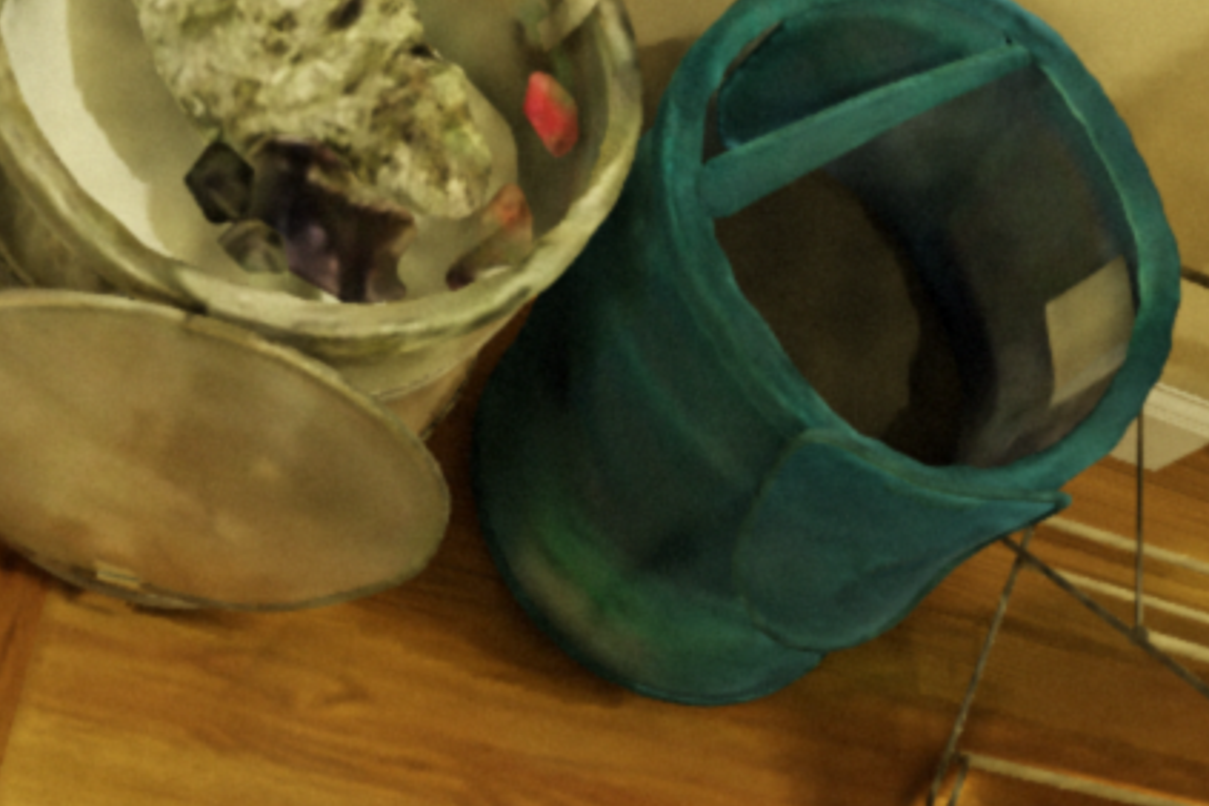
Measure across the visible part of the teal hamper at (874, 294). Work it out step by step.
Physical size ≈ 65.1 cm
Endpoints: (632, 691), (1042, 20)
Size in the image = sqrt((1042 - 632)^2 + (691 - 20)^2) = 786 px
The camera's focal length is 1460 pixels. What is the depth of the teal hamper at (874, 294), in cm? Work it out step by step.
Depth = focal length * physical size / size in the image = 1460 * 65.1 / 786 = 120.9 cm
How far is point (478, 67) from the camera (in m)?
1.153
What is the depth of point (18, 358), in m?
0.908
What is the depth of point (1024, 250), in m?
1.235
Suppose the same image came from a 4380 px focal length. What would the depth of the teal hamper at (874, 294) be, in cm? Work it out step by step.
Depth = focal length * physical size / size in the image = 4380 * 65.1 / 786 = 362.8 cm
